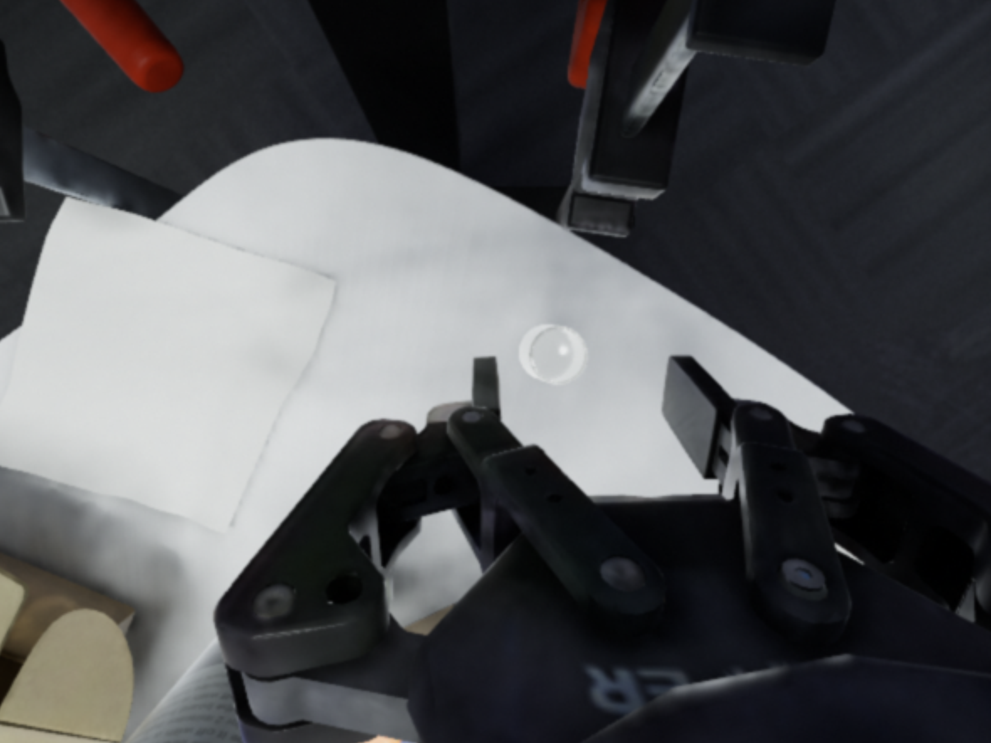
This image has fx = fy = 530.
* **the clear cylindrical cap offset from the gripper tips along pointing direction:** 0.9 inches
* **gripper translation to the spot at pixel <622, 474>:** right by 1.2 inches, then down by 2.6 inches, then forward by 1.4 inches
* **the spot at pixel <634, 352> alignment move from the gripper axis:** right by 1.4 inches, then down by 0.6 inches
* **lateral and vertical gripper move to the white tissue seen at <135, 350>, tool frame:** left by 7.0 inches, then down by 0.5 inches
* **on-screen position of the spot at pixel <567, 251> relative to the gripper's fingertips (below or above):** above
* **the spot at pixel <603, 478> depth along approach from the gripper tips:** 1.4 inches
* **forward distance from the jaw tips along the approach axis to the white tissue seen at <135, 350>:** 2.1 inches
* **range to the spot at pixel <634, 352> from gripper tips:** 2.7 inches
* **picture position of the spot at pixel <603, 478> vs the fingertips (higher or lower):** lower
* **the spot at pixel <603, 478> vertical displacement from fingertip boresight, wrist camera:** down by 2.6 inches
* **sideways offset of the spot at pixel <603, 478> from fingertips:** right by 0.9 inches
